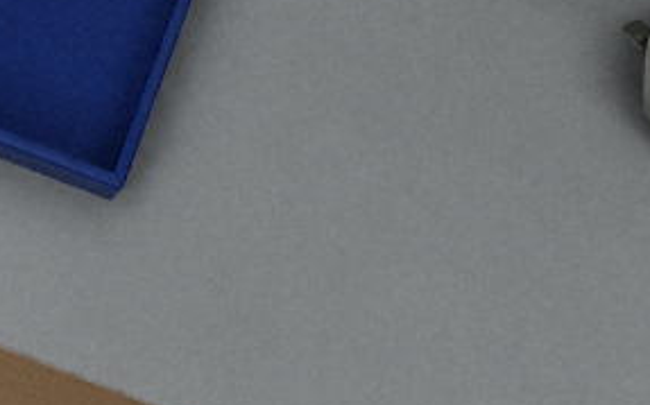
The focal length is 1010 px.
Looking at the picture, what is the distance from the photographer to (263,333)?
263 mm

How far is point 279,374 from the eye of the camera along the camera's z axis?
0.861ft

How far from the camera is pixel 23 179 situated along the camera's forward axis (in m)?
0.248

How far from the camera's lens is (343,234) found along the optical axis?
276 millimetres

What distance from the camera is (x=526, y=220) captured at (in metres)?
0.296

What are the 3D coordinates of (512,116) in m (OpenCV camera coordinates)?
(0.053, -0.025, 0.301)

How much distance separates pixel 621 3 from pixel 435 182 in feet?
0.283

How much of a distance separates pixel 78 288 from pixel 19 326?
0.057 feet

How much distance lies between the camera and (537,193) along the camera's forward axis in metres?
0.299

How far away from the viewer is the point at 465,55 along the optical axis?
299 millimetres

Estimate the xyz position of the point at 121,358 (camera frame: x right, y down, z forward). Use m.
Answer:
(-0.051, 0.039, 0.248)

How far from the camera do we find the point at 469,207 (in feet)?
0.954

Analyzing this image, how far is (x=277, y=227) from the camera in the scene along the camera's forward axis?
270 millimetres

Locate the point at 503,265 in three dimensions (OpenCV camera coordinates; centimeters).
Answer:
(4.9, 1.8, 29.1)
